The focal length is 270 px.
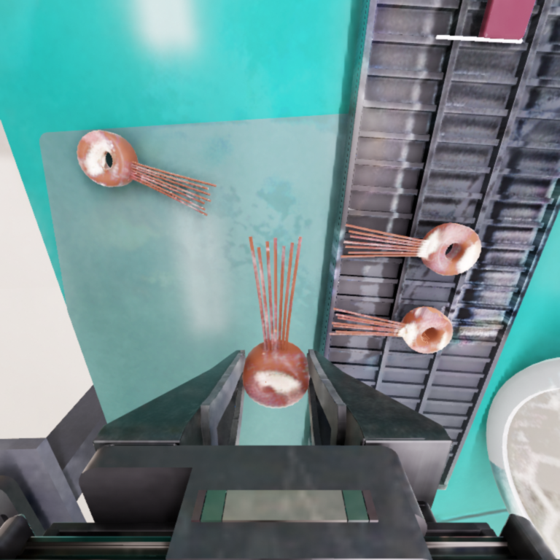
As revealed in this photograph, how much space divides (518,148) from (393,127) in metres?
0.079

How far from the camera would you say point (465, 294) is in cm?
20.5

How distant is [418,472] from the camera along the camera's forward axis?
0.219 ft

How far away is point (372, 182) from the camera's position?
17.7cm

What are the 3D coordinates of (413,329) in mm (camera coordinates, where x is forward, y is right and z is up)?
(189, 92, -34)

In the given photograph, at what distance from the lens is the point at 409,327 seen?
0.191m

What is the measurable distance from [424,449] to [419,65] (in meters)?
0.189

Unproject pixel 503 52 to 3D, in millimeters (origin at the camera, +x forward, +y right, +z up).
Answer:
(152, 124, 126)

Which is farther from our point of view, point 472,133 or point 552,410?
point 552,410

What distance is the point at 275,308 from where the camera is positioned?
0.121 meters

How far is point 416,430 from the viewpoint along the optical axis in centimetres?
6.6

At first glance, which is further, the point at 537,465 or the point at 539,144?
the point at 537,465

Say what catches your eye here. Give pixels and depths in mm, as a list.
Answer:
- copper coil [279, 392]: 132 mm
- dark red block [504, 23]: 138 mm

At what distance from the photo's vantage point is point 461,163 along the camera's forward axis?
0.565ft

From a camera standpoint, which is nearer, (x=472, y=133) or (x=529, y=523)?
(x=529, y=523)

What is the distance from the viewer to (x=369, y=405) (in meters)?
0.077

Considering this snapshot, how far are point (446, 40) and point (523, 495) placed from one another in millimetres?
343

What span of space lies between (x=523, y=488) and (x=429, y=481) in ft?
0.875
